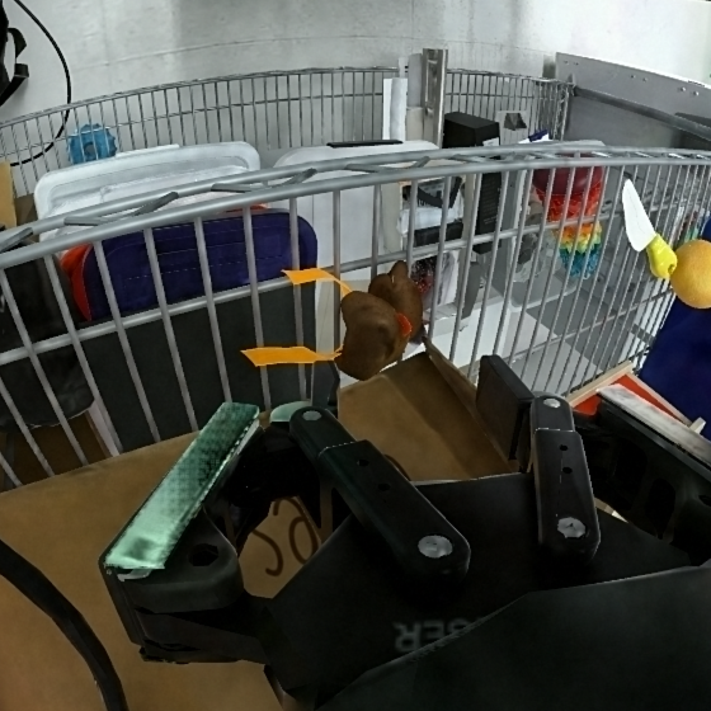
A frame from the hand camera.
(1) Can you tell how far the point at <356, 366> is from the camera? Answer in a sentence.
Solution: Along the camera's viewing axis, the point at <356, 366> is 20.4 centimeters out.
(2) How far away from the viewer does the knife @ <637, 226> sit? Answer in a sentence.
Solution: The range from the camera to the knife @ <637, 226> is 31.6 centimeters.
(3) Which object lies further away from the lens, the brown toy @ <380, 345> or the point at <196, 465>? Answer in a sentence.
Solution: Comparing the point at <196, 465> and the brown toy @ <380, 345>, the more distant object is the brown toy @ <380, 345>.
(4) Depth to the point at <128, 161>, please. Answer in a sentence.
Solution: The distance from the camera to the point at <128, 161> is 49.5 centimeters.
(5) Need to know how much deeper the point at <302, 27> is than the point at <245, 211>. Answer in a sentence.
Solution: Along the viewing axis, the point at <302, 27> lies beyond the point at <245, 211> by 57.2 centimeters.
(6) How far away does the point at <55, 249> sit from the point where this was shot? Answer in a sentence.
Solution: The distance from the camera to the point at <55, 249> is 14.4 centimeters.
(7) What's the z-distance of the point at <3, 429> from the camera? Answer in a sentence.
Solution: In camera coordinates, the point at <3, 429> has a depth of 54.9 centimeters.
